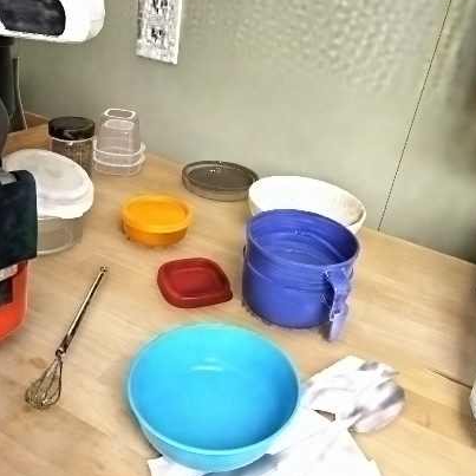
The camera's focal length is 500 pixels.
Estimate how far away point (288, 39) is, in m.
0.647
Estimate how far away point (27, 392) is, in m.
0.355
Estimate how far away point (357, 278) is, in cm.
56.0
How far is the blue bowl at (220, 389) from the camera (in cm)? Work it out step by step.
True span ~ 11.4 cm
Opposite edges: (157, 337), (269, 450)
Span in pixels = sqrt((269 - 157)**2 + (450 - 337)**2) = 159 px
Distance from the camera = focal length * true span / span in pixels = 500 * 11.4 / 159 = 35.8 cm
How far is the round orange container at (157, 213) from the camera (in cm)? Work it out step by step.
True span ~ 7.7 cm
Opposite edges: (121, 213), (192, 213)
Span in pixels = 192 - 121 = 71 px
Distance from the camera = focal length * true span / span in pixels = 500 * 7.7 / 71 = 54.2 cm
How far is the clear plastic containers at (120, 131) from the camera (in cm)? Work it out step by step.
True span ~ 7.7 cm
Opposite edges: (117, 163), (123, 109)
Span in pixels = sqrt((123 - 117)**2 + (163 - 109)**2) = 54 px
Distance from the camera = focal length * true span / span in pixels = 500 * 7.7 / 54 = 71.3 cm
